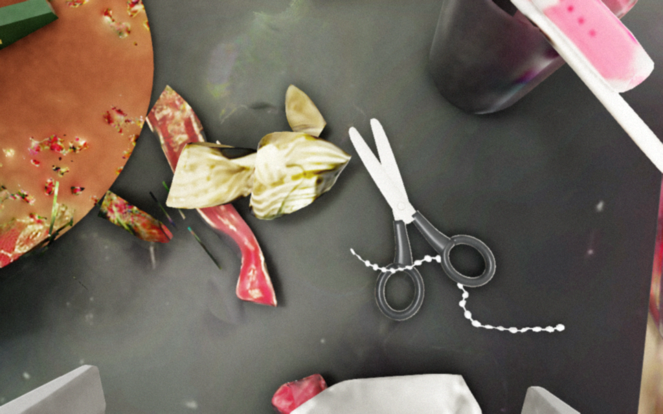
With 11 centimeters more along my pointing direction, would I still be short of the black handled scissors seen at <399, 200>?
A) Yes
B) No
A) Yes

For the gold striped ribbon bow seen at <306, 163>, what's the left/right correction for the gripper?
left by 1.5 centimeters

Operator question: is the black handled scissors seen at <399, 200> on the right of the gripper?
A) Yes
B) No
A) Yes

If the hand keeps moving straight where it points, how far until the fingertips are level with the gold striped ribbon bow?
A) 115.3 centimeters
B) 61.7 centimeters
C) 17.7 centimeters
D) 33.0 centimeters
C) 17.7 centimeters

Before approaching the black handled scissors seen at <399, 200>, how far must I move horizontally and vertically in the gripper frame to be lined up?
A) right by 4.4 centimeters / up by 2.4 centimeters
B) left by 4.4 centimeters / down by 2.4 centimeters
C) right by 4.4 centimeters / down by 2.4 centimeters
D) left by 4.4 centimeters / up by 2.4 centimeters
C) right by 4.4 centimeters / down by 2.4 centimeters

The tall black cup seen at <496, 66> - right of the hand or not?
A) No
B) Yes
B) Yes

